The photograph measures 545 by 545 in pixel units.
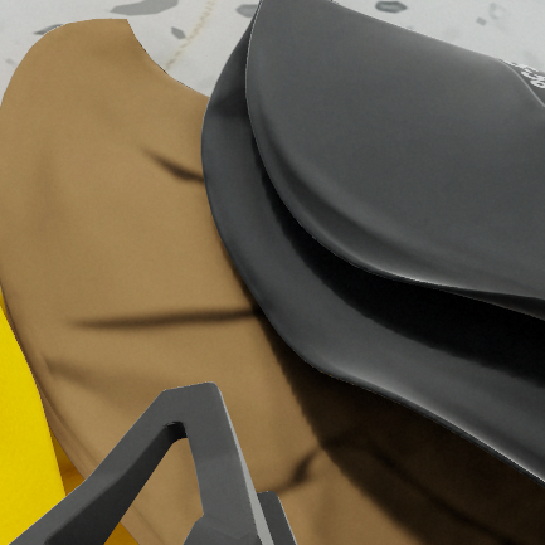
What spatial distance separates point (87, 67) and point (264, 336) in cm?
13.9

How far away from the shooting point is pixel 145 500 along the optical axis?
527mm

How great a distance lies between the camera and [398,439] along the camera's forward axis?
55.9 centimetres

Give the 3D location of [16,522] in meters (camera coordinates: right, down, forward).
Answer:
(-0.073, 0.071, 0.514)

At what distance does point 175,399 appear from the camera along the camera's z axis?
42.4cm

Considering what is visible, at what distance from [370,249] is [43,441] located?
0.119 meters

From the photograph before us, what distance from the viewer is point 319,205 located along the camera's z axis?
58.9 cm

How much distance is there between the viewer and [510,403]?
53.6 cm

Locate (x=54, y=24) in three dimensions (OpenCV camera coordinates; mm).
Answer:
(-90, -102, 749)

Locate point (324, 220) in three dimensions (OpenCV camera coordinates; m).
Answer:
(0.017, -0.017, 0.582)

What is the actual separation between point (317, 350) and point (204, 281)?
5.9 cm

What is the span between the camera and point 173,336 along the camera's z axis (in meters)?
0.570

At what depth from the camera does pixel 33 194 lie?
599mm

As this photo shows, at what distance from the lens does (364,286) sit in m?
0.583

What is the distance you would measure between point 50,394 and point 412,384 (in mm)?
109

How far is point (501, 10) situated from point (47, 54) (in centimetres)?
21.4

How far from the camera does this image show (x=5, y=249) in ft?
1.900
